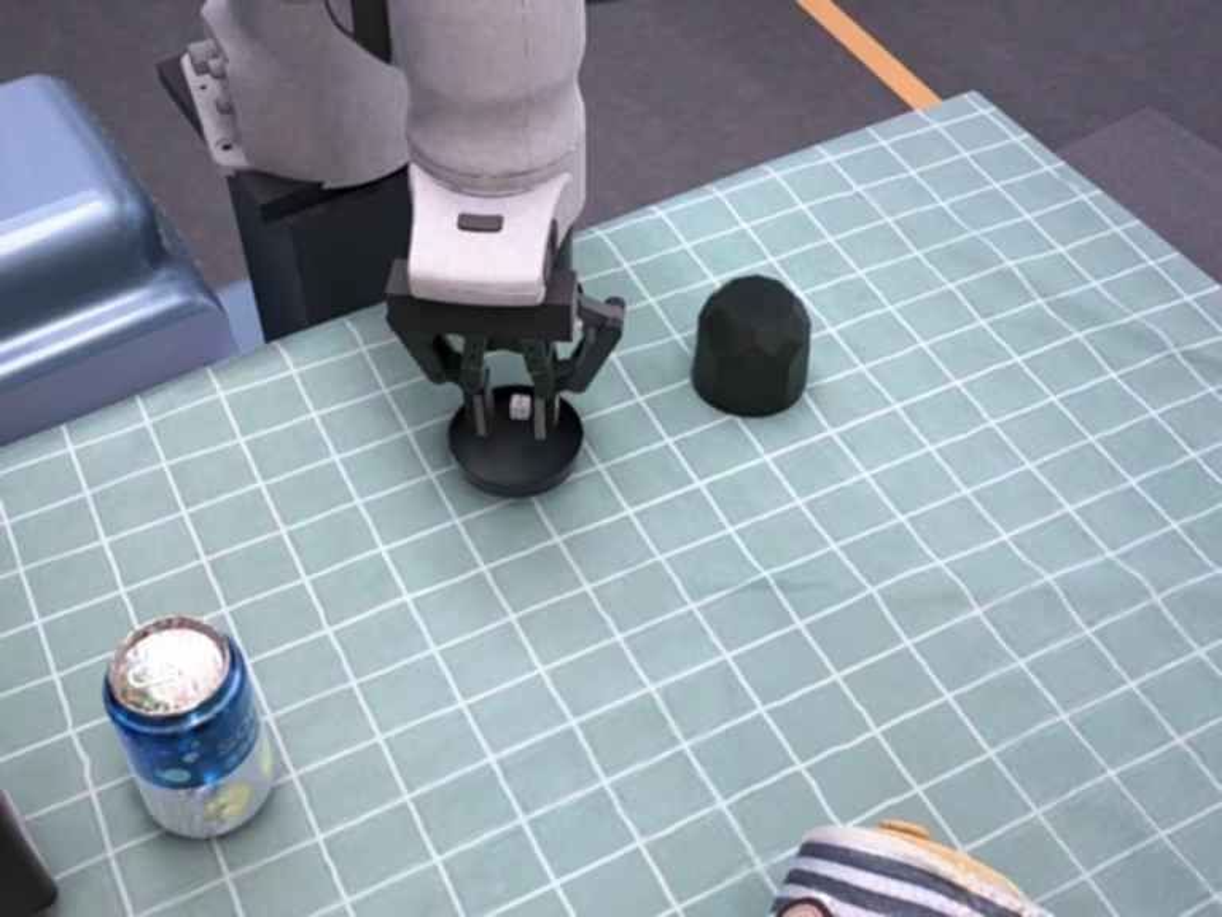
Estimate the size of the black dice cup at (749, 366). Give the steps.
Physical size ≈ 8.8 cm
Edge pixels: (741, 416), (764, 277)
Size in the image = √((764 − 741)² + (416 − 277)²) = 141 px
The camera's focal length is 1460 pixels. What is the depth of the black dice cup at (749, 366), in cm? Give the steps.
Distance from the camera = focal length × physical size ÷ size in the image = 1460 × 8.8 ÷ 141 = 91.1 cm
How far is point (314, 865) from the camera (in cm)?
72.1
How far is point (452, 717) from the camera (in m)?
0.776
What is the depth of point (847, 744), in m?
0.769
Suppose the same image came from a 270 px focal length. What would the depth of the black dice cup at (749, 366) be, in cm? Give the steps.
Distance from the camera = focal length × physical size ÷ size in the image = 270 × 8.8 ÷ 141 = 16.9 cm
